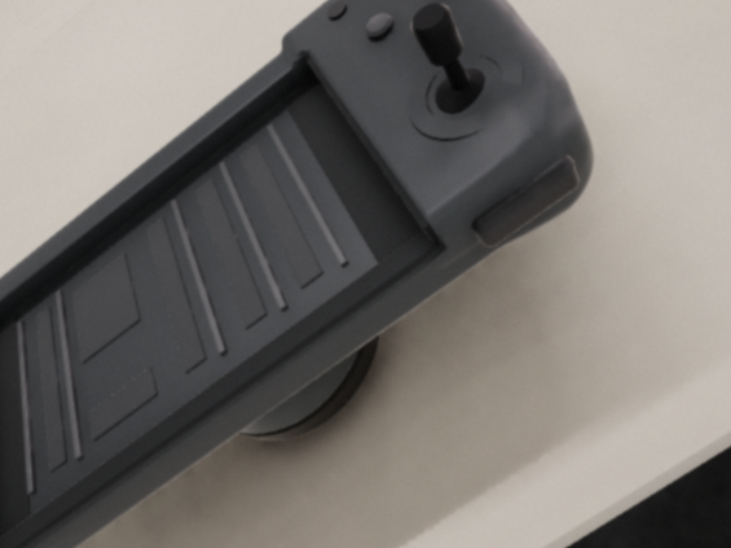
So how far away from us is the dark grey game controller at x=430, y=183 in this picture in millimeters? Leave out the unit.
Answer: 112
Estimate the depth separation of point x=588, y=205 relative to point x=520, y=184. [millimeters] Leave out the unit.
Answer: 53
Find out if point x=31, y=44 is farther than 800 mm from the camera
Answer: No.
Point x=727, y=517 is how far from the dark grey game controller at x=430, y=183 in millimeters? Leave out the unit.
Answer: 814
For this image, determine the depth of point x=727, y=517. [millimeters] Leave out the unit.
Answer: 725
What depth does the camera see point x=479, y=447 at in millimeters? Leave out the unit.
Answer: 147
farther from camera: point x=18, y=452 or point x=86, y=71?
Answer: point x=86, y=71
